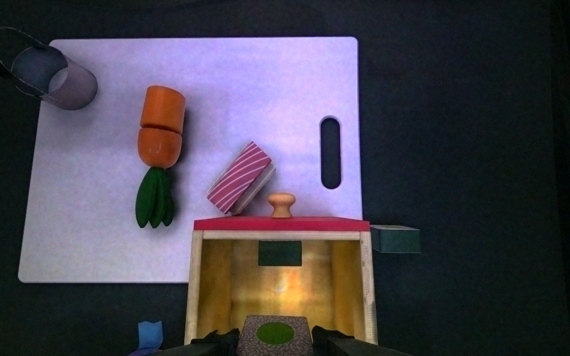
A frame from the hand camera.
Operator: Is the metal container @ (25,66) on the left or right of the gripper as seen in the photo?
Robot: I'm going with left.
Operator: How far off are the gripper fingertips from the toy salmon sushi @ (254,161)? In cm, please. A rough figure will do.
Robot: 14 centimetres.
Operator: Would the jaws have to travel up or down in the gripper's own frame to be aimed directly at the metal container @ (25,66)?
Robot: You'd move up.
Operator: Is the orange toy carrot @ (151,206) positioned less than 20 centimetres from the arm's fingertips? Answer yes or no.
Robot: Yes
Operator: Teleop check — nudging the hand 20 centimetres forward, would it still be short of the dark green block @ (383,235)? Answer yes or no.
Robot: No
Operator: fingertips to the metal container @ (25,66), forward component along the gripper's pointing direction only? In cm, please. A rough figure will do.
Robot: Around 8 centimetres forward.
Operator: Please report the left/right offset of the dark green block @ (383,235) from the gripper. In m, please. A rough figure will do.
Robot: Something like 0.09 metres right.
